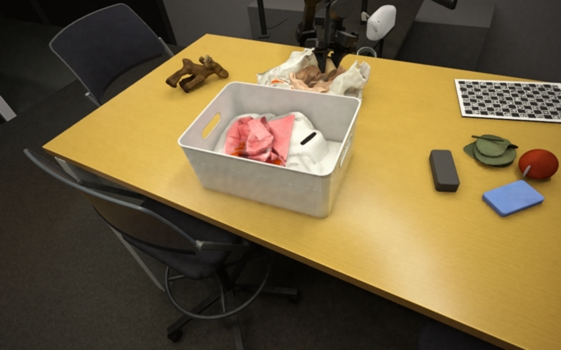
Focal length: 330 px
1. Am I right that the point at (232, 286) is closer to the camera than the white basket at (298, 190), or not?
no
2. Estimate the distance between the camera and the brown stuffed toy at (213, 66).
In this image, the depth of the brown stuffed toy at (213, 66) is roughly 1.25 m.
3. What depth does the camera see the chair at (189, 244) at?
Relative to the camera, the chair at (189, 244) sits at a depth of 0.84 m.
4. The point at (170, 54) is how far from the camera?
As far as I can tell, the point at (170, 54) is 1.71 m from the camera.
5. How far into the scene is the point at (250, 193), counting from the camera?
The range from the camera to the point at (250, 193) is 0.83 m.
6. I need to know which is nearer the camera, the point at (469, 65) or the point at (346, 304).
When the point at (469, 65) and the point at (346, 304) are compared by distance to the camera, the closer is the point at (346, 304).
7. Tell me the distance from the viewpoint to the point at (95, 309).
From where the picture was taken, the point at (95, 309) is about 1.76 m away.
